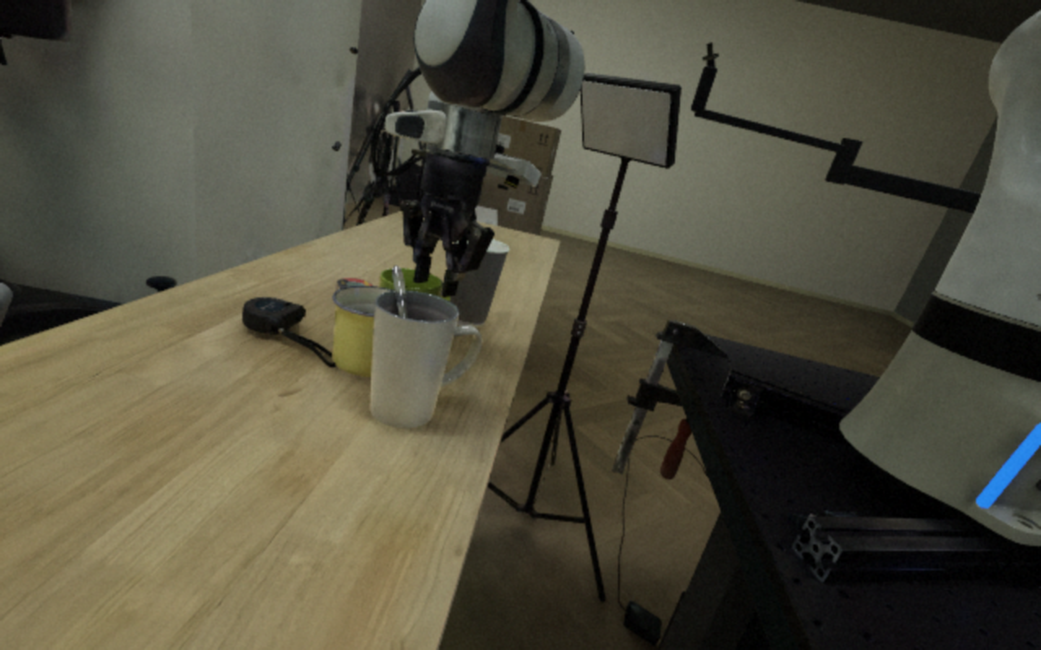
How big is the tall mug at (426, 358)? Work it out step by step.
Real size ≈ 13.9 cm
Edge pixels: (423, 423), (429, 294)
Size in pixels = √((429 - 423)² + (423 - 294)²) = 129 px
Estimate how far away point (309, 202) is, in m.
2.26
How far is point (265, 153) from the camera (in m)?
1.88
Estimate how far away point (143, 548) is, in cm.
33.4
